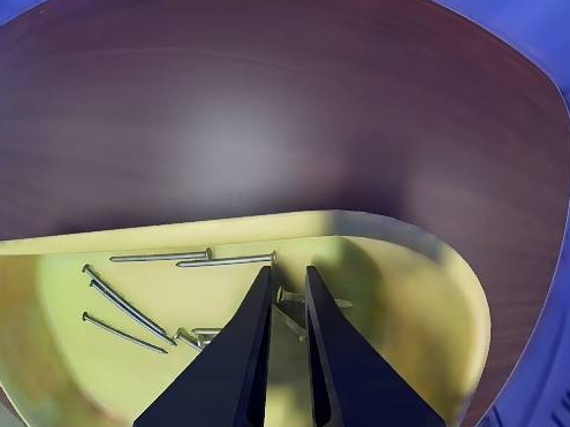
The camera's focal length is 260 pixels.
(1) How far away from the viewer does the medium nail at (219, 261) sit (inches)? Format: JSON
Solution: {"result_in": 4.3}
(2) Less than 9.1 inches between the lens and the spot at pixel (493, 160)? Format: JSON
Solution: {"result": true}
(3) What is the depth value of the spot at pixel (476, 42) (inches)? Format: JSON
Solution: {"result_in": 4.0}
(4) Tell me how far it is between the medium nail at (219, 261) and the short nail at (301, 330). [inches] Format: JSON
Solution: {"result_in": 2.0}
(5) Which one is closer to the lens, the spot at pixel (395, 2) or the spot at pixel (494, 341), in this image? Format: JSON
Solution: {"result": "spot at pixel (395, 2)"}
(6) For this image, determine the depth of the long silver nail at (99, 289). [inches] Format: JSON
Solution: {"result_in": 4.4}
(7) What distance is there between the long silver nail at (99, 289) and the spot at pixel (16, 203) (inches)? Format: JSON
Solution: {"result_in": 4.3}
